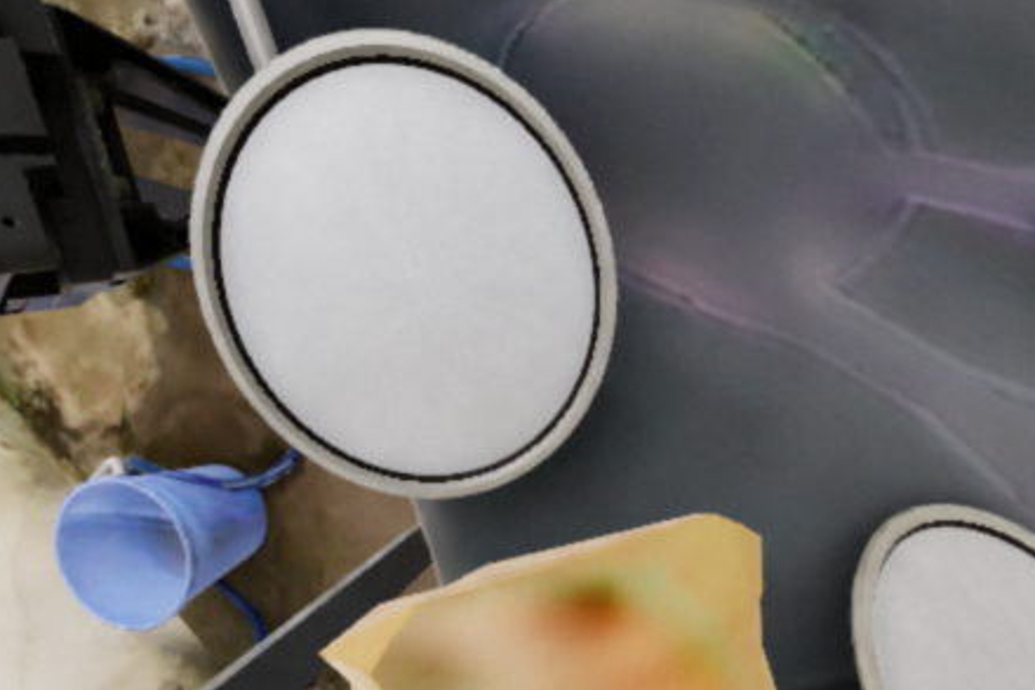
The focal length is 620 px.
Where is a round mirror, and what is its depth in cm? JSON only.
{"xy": [394, 354], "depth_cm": 16.4}
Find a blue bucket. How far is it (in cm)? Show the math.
Position in the image: (187, 516)
Opposite edges: (101, 465), (203, 590)
Span in pixels = √((203 - 101)² + (590 - 465)²) = 161 px
Actual span ≈ 26.5 cm
Depth = focal length × actual span / span in pixels = 620 × 26.5 / 161 = 102.0 cm
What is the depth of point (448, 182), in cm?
15.3
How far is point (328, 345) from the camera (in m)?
0.160
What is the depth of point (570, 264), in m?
0.166
